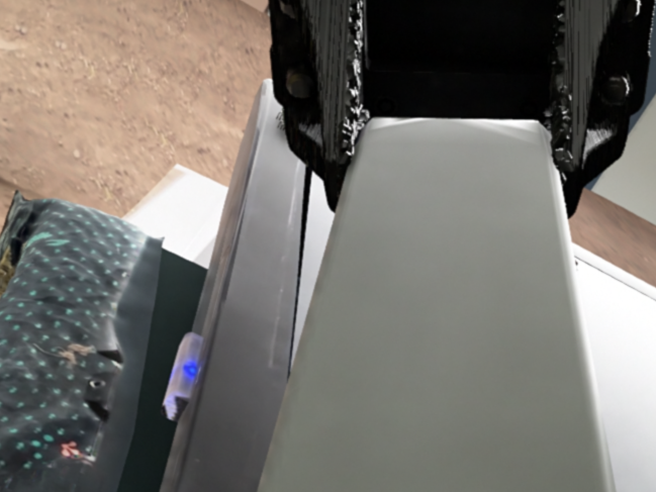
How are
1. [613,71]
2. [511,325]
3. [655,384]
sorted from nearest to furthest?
[511,325] → [613,71] → [655,384]

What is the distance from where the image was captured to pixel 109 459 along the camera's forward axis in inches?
19.12

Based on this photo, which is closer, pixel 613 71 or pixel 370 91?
pixel 613 71

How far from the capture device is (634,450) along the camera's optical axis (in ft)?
1.574

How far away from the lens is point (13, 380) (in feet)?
1.641

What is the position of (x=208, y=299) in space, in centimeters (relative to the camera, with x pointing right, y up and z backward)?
(-5.4, -2.5, -53.9)

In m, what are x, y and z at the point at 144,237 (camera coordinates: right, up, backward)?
(-0.105, 0.004, -0.675)

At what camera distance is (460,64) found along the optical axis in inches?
12.12

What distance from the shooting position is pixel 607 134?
0.284 metres

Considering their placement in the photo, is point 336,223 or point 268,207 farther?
point 268,207

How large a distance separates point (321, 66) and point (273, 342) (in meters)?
0.168

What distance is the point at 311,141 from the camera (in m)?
0.279

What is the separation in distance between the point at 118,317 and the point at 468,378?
17.78 inches

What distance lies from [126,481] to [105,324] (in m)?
0.112

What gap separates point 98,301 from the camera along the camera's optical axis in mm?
587

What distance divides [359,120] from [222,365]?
0.378 ft

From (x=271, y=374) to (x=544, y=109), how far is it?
132 mm

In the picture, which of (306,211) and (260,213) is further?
(306,211)

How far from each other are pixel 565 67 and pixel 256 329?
0.187 m

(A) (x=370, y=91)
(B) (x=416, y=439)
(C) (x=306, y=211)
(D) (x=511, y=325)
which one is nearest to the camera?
(B) (x=416, y=439)

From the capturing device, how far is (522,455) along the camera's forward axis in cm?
13.6

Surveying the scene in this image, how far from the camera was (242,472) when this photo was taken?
1.063 feet

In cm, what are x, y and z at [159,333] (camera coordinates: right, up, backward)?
(-8.5, -4.4, -59.5)
